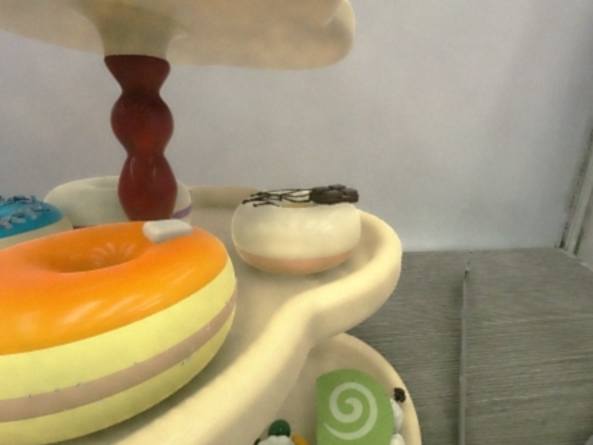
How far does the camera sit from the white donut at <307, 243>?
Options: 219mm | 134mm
134mm
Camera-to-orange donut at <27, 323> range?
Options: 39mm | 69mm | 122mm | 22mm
69mm
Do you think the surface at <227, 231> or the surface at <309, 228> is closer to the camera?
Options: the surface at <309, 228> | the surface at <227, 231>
the surface at <309, 228>
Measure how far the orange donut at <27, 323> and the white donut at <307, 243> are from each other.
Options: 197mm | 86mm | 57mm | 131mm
86mm
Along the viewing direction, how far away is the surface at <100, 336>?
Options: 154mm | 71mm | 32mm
71mm
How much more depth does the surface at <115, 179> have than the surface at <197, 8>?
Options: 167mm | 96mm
96mm
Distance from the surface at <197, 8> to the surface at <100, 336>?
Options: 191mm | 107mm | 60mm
107mm
